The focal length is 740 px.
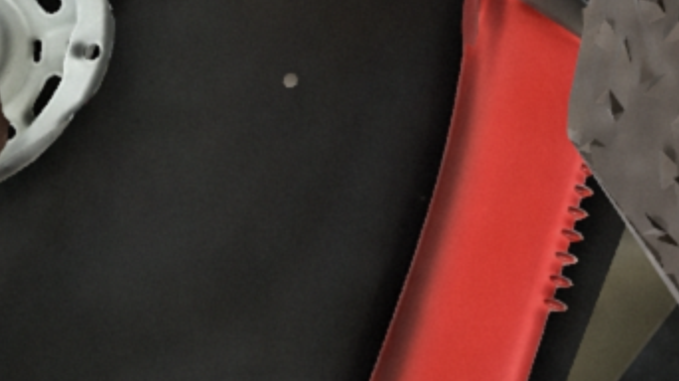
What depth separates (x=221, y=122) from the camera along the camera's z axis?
0.20 m

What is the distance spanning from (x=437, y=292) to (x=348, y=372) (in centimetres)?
3.2

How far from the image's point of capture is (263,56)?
20.4 cm

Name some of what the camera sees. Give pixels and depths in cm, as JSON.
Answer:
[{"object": "red box cutter knife", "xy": [423, 372], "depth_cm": 17.9}]

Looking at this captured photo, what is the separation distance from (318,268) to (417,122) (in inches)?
1.89

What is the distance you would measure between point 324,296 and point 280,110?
0.05 m

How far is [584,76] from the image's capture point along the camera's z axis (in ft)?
0.26

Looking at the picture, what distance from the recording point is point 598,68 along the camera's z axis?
7.6 cm

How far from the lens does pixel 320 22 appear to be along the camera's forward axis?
0.21 m

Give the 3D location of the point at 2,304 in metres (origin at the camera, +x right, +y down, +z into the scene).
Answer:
(-0.085, 0.028, 0.190)

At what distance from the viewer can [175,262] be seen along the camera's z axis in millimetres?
194

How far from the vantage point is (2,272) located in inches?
7.52

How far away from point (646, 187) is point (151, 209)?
0.15 meters

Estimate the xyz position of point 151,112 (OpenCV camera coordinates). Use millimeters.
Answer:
(-51, -22, 199)

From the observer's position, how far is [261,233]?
0.20m
